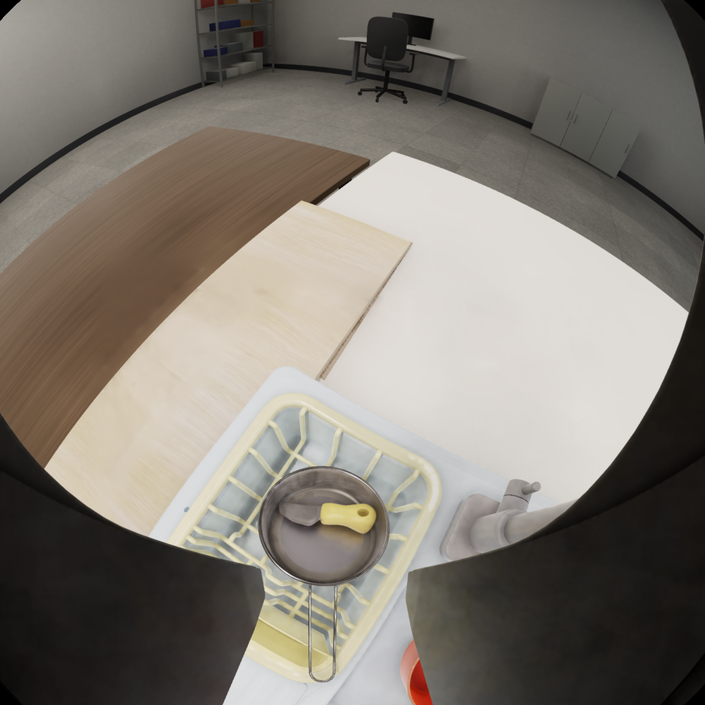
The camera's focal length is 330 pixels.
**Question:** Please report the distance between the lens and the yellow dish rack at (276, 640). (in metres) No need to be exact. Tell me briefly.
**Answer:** Roughly 0.17 metres.

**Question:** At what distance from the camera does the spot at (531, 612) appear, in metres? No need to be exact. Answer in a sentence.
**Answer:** The camera is 0.02 metres from the spot at (531, 612).

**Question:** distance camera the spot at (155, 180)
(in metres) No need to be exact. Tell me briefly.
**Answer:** 0.65 metres from the camera.

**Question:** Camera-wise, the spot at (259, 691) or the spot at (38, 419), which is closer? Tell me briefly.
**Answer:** The spot at (259, 691), by the look of it.

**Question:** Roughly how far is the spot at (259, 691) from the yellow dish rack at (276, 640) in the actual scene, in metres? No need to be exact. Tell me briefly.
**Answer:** Close to 0.04 metres.

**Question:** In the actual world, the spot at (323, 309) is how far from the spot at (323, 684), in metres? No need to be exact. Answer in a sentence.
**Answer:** I'd say 0.39 metres.

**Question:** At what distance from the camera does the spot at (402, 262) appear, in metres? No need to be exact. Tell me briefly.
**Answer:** 0.50 metres or so.

